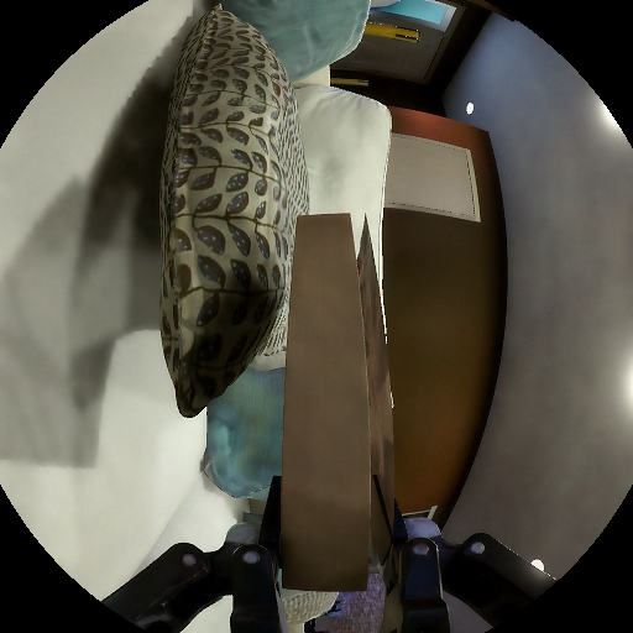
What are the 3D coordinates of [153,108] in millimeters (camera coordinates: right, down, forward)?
(-177, -227, 157)

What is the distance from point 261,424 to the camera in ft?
1.312

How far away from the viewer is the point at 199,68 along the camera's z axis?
0.399ft

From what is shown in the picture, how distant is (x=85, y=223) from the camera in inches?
4.80

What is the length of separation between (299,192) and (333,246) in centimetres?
32.1

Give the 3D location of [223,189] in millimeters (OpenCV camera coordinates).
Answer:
(-57, -77, 130)

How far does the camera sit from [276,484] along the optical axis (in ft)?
0.271

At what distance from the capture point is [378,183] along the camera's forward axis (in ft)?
2.003

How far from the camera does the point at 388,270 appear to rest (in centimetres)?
190.3

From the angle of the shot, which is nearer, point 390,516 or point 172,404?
point 390,516

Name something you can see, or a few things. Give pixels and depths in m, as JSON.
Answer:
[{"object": "patterned pillow", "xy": [247, 99], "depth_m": 0.143}, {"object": "rectangular box", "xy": [349, 315], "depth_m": 0.095}]

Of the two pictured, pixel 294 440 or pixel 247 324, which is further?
pixel 247 324

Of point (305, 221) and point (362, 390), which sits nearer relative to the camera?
point (362, 390)

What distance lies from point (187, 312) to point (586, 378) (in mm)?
2041

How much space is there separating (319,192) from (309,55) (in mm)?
339

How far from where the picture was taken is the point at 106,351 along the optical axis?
0.157 meters

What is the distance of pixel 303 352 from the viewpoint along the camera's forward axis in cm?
8.9

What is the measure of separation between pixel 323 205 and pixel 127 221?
476mm
